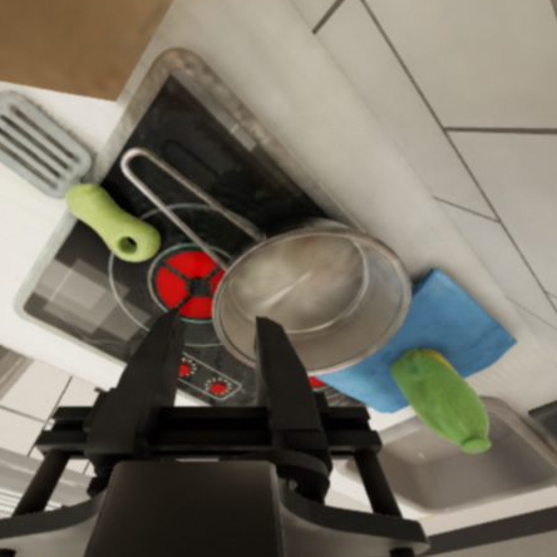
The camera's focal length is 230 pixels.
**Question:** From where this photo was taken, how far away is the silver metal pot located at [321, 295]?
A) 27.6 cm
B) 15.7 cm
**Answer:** B

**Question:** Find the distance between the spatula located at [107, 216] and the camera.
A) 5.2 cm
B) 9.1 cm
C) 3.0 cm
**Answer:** B

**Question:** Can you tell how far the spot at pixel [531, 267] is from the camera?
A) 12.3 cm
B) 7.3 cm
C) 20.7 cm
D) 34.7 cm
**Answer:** A

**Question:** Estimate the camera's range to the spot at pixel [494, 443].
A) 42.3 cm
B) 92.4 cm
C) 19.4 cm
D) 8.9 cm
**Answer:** A

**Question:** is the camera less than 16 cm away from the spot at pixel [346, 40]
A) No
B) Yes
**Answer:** B

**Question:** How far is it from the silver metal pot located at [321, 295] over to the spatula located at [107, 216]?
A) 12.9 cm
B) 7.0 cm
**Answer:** A

